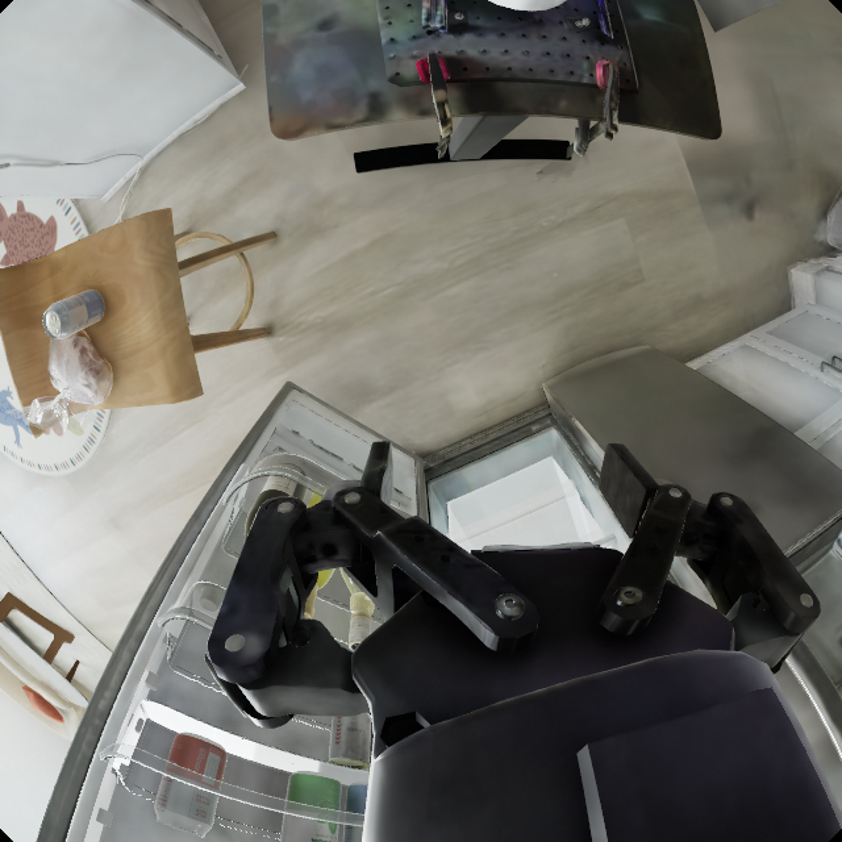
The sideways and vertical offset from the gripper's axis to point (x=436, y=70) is 2 cm to the left and 30 cm up.
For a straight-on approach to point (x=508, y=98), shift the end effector 6 cm to the right and 28 cm up.
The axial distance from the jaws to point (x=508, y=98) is 32 cm.
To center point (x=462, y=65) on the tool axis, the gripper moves 1 cm to the right and 32 cm up.
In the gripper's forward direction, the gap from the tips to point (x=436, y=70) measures 28 cm.
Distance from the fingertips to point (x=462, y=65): 44 cm.
